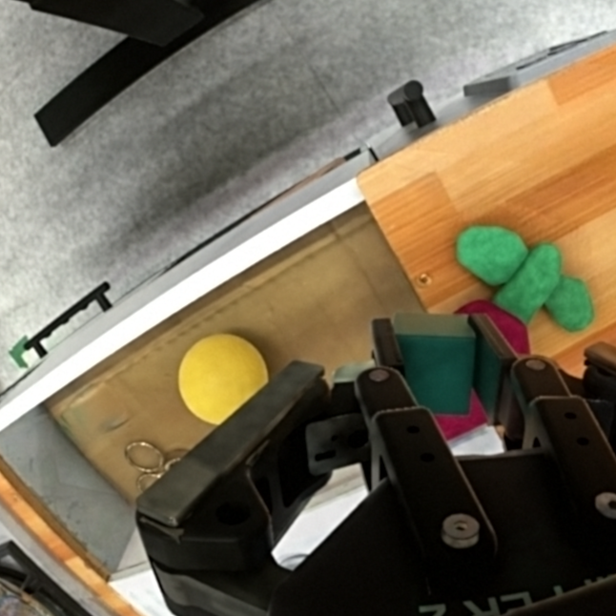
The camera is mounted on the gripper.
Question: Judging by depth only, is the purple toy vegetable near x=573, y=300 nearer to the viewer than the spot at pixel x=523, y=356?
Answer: No.

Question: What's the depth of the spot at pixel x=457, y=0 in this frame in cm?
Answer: 68.0

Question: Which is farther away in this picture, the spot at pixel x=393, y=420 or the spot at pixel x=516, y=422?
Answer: spot at pixel x=516, y=422

